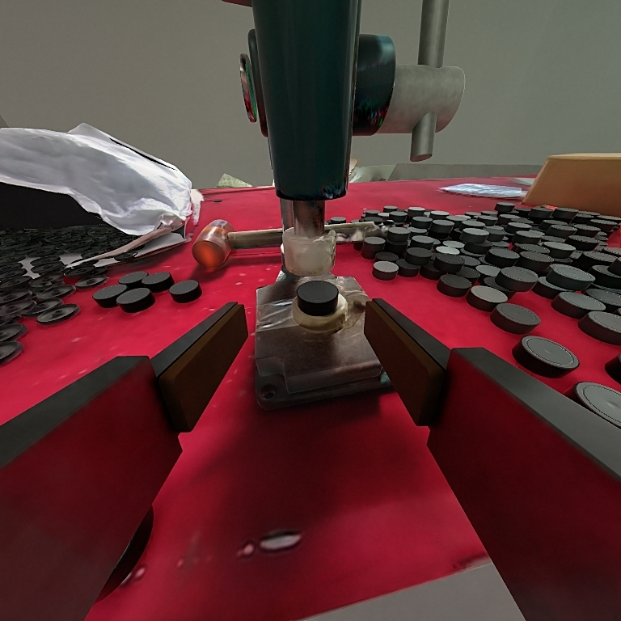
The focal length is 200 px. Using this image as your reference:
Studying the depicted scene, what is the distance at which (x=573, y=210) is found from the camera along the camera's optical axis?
40.1 cm

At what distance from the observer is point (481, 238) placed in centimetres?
30.2

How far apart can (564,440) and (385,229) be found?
36.9 cm

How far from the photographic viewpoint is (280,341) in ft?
0.50

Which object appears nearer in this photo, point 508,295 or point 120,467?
point 120,467

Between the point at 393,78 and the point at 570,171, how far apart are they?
2.602ft

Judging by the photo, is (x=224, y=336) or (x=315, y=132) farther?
(x=315, y=132)

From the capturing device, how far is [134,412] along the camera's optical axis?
0.111 ft

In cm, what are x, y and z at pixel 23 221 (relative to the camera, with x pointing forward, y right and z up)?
(48.4, -69.6, 21.5)

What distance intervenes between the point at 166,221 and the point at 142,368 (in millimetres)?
413

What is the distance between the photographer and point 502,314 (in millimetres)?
198

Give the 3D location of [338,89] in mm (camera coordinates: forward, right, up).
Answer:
(85, 12, 94)

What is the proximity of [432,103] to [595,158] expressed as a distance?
0.75 meters

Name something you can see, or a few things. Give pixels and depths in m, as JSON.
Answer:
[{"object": "press", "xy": [304, 112], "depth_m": 0.086}, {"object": "mallet", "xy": [217, 251], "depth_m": 0.299}, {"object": "black cap", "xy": [571, 276], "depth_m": 0.226}]

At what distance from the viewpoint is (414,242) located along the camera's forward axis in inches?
12.84

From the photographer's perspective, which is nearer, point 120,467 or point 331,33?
point 120,467

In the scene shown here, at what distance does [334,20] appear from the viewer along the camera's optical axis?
0.07 metres

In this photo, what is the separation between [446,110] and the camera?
119mm
